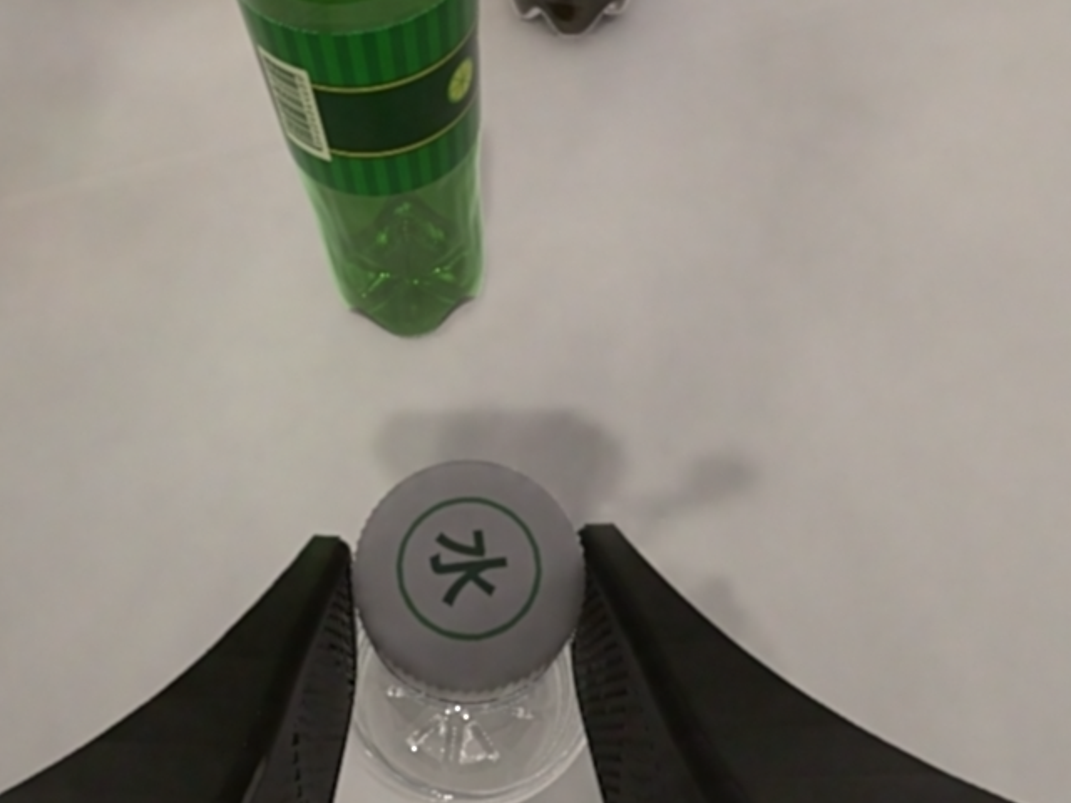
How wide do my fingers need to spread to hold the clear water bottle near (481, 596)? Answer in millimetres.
30
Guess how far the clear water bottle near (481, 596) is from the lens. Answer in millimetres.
103
